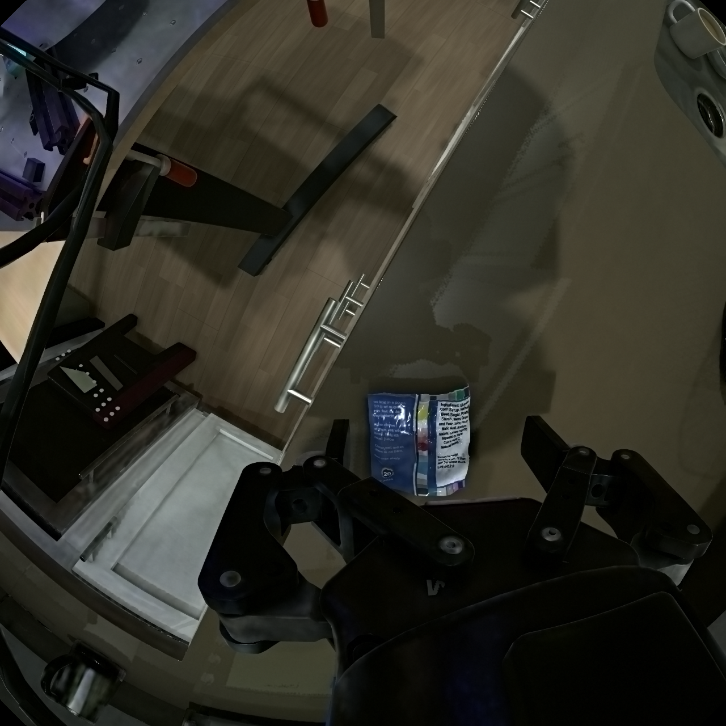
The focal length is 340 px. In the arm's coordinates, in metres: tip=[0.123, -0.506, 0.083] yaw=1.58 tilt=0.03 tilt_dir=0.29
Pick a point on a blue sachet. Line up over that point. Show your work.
Blue sachet: at (403, 448)
Where the gripper would land: (428, 402)
Error right in the picture ≈ -0.013 m
Error up in the picture ≈ -0.032 m
Picture right, in the arm's axes = (cos(yaw), sin(yaw)) = (cos(1.58), sin(1.58)) = (-0.009, 1.000)
Picture up, in the arm's axes = (-sin(yaw), cos(yaw)) = (-1.000, -0.009)
Move = error right * picture right + error up * picture up = -0.013 * (-0.009, 1.000) + (-0.032) * (-1.000, -0.009) = (0.032, -0.013) m
New position = tip + move = (0.123, -0.506) + (0.032, -0.013) = (0.155, -0.519) m
Length of the move = sqrt(0.032^2 + (-0.013)^2) = 0.035 m
Lined up to begin with (within 0.02 m)? 0.035 >= 0.02, so no
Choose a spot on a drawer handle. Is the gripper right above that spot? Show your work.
Drawer handle: at (297, 368)
Where the gripper would land: (428, 402)
Error right in the picture ≈ -0.106 m
Error up in the picture ≈ -0.020 m (measured in the arm's xy plane; from this camera angle, the point appears above the landing spot)
Picture right, in the arm's axes = (cos(yaw), sin(yaw)) = (cos(1.58), sin(1.58)) = (-0.009, 1.000)
Picture up, in the arm's axes = (-sin(yaw), cos(yaw)) = (-1.000, -0.009)
Move = error right * picture right + error up * picture up = -0.106 * (-0.009, 1.000) + (-0.020) * (-1.000, -0.009) = (0.021, -0.106) m
New position = tip + move = (0.123, -0.506) + (0.021, -0.106) = (0.144, -0.612) m
Length of the move = sqrt(0.021^2 + (-0.106)^2) = 0.108 m
Lined up (within 0.02 m)? 0.108 >= 0.02, so no
